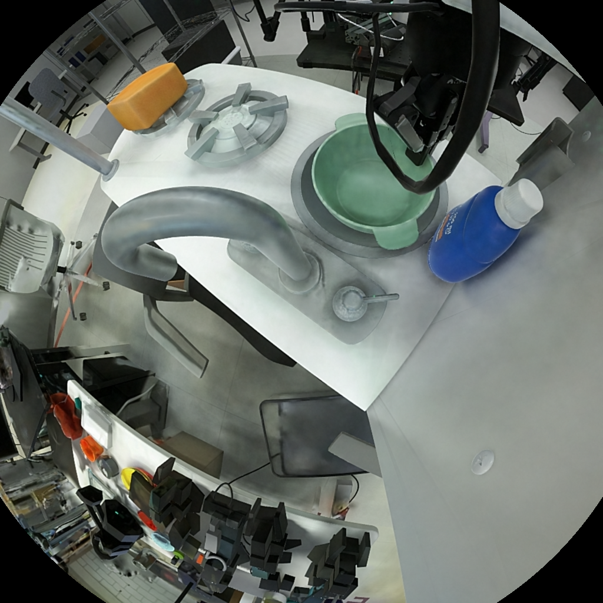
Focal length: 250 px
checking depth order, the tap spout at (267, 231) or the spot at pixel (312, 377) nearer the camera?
The tap spout at (267, 231).
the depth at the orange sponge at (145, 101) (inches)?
8.3 inches.
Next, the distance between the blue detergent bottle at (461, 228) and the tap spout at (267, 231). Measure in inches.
5.1 inches.
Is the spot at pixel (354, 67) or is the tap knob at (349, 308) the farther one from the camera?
The spot at pixel (354, 67).
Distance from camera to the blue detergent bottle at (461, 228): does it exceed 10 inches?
No.
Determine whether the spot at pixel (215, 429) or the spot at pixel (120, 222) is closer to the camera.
The spot at pixel (120, 222).
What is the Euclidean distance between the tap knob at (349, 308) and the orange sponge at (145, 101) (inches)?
14.7 inches.
